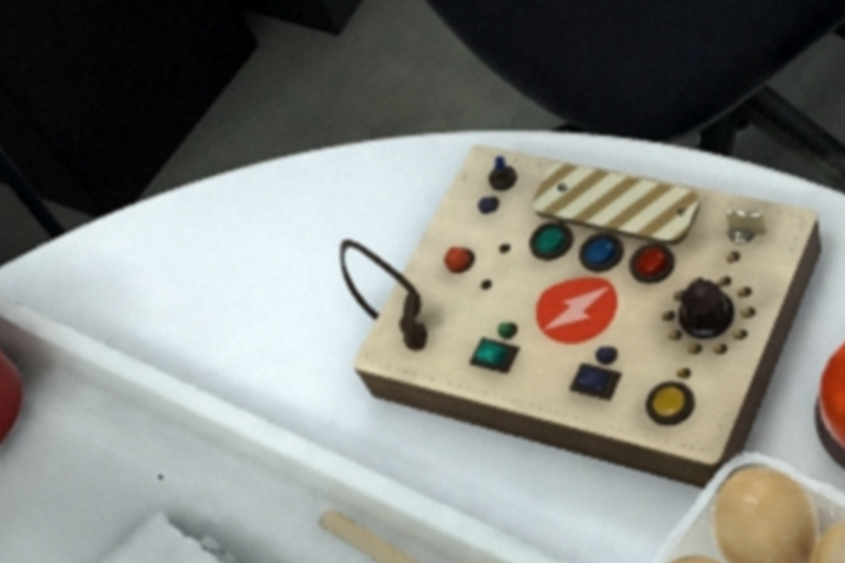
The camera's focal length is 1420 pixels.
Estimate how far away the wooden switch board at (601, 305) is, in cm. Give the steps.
Real span ≈ 19.7 cm
Edge pixels: (413, 254), (780, 355)
Apparent span = √((780 - 413)² + (355 - 254)²) = 381 px
Distance = focal length · real span / apparent span = 1420 · 19.7 / 381 = 73.4 cm
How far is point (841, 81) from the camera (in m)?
1.73
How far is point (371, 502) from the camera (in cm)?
66.1
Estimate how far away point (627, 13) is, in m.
1.19
